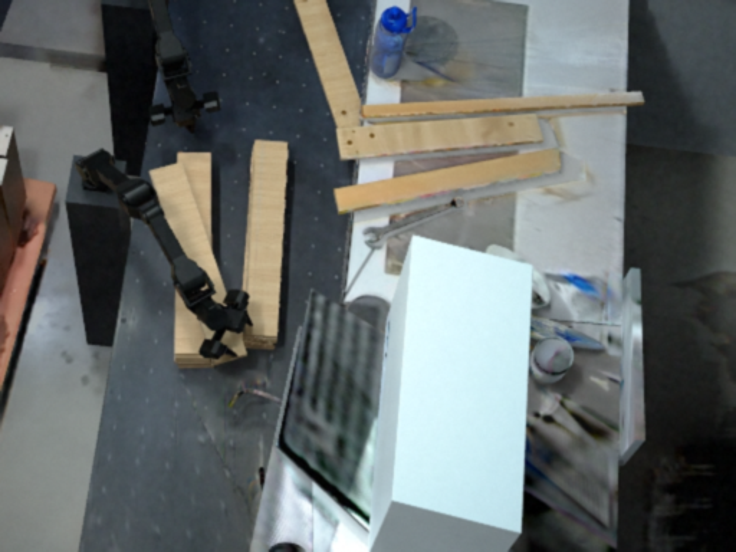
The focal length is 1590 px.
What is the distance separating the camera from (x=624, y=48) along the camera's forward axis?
453.1cm

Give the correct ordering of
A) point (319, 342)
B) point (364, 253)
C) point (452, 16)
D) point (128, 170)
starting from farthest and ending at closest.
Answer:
1. point (128, 170)
2. point (452, 16)
3. point (364, 253)
4. point (319, 342)

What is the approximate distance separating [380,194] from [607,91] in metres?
0.74

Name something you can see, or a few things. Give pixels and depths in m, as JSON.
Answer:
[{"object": "wide orange wood strip", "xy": [437, 186], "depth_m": 4.273}, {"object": "narrow wood strip", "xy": [511, 102], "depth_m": 4.400}, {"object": "salmon-pink platform", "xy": [9, 304], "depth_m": 4.992}, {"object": "drilled board", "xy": [454, 134], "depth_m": 4.346}, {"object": "stack board", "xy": [263, 219], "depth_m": 4.225}]

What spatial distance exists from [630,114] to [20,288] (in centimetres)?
211.6

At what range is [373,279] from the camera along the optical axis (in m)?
4.17

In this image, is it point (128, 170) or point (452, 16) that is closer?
point (452, 16)

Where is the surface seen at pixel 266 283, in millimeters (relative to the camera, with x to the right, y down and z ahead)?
(-264, 21, 4151)

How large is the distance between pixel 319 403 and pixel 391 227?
59.5 cm

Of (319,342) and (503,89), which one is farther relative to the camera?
(503,89)

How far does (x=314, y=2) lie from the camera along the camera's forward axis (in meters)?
4.61

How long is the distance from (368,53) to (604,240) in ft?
2.76

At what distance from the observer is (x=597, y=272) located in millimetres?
4235

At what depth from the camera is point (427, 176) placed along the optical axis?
428.2cm

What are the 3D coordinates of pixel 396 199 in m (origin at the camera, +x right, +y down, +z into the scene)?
(0.075, -0.205, 4.246)

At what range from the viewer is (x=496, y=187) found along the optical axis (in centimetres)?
431.1

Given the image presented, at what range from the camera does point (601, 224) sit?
4294 mm

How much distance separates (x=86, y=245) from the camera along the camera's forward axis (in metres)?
4.42
